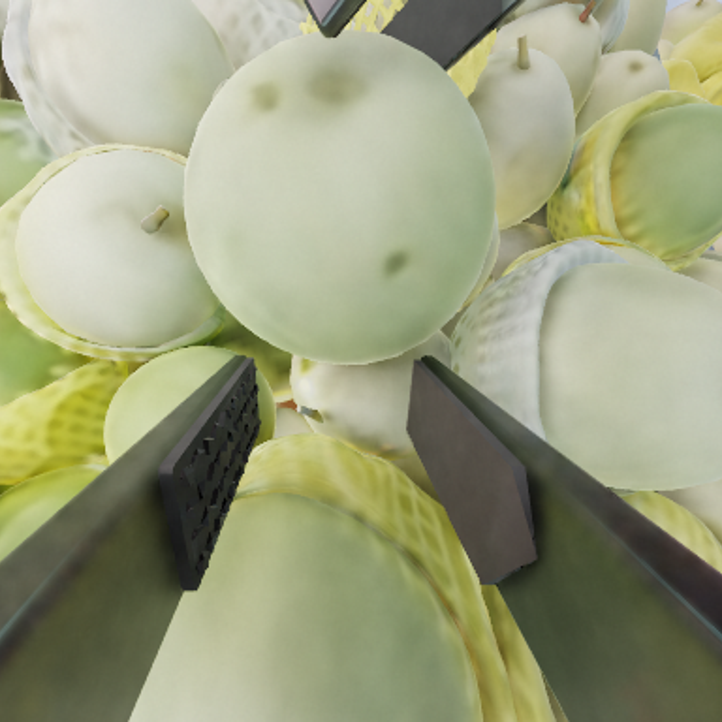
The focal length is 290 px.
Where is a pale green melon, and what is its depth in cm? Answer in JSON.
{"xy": [346, 136], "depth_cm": 5.8}
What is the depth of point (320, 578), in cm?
6.9
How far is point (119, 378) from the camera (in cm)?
15.1
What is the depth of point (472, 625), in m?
0.082
